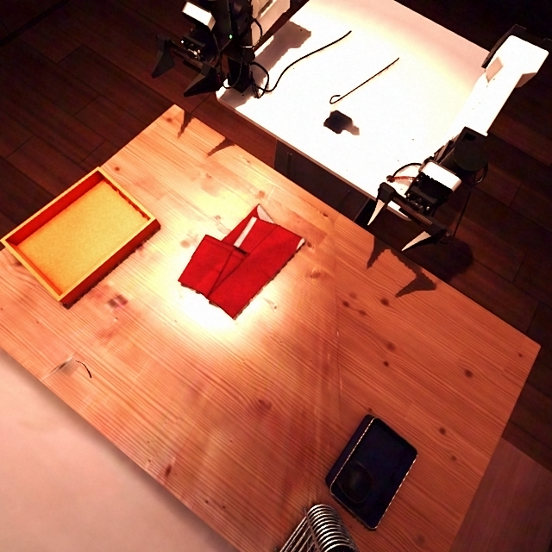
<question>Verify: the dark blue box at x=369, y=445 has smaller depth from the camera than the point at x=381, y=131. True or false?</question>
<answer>true</answer>
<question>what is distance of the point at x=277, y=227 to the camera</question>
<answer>approximately 756 millimetres</answer>
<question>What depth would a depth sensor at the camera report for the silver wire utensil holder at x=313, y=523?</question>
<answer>approximately 556 millimetres</answer>
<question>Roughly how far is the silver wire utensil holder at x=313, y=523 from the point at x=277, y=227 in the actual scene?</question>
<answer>approximately 624 millimetres</answer>
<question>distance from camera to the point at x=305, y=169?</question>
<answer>approximately 1128 millimetres</answer>
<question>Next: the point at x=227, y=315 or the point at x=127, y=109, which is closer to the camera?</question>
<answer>the point at x=227, y=315</answer>
